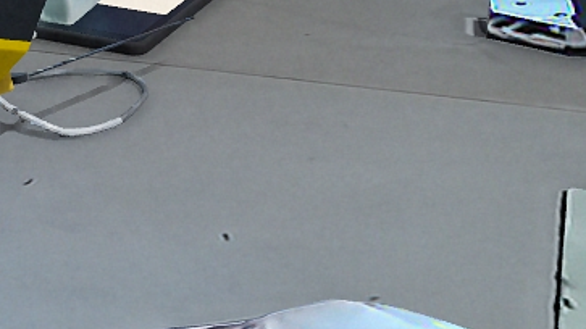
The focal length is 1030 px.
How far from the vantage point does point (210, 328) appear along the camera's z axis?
0.42 metres

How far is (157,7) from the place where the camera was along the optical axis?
2.388ft

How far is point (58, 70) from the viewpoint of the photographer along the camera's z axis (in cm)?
64.1

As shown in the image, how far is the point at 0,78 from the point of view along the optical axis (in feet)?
1.66

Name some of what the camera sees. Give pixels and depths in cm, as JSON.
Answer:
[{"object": "white charging cable", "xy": [117, 71], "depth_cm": 64.4}]

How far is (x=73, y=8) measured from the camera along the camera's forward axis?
69.2cm

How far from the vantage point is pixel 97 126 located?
1.894 ft
